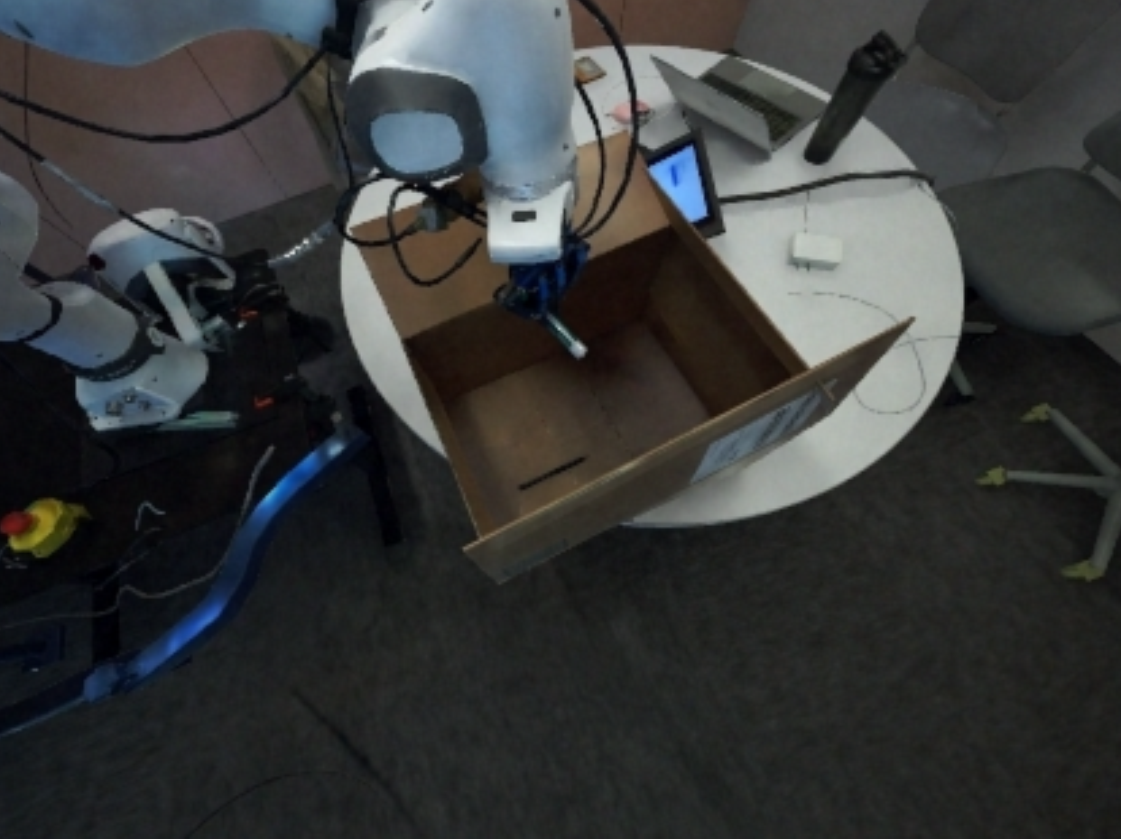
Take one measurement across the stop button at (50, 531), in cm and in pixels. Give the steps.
Physical span ≈ 9.5 cm
Edge pixels: (43, 501), (55, 554)
Apparent span = sqrt((55 - 43)^2 + (554 - 501)^2) = 54 px
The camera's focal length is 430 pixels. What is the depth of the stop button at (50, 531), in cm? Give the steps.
Distance = focal length * physical span / apparent span = 430 * 9.5 / 54 = 75.6 cm
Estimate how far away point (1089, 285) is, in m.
1.045
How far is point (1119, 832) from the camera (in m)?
1.073
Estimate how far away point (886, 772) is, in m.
1.151
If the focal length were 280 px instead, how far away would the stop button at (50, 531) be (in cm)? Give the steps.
Distance = focal length * physical span / apparent span = 280 * 9.5 / 54 = 49.3 cm
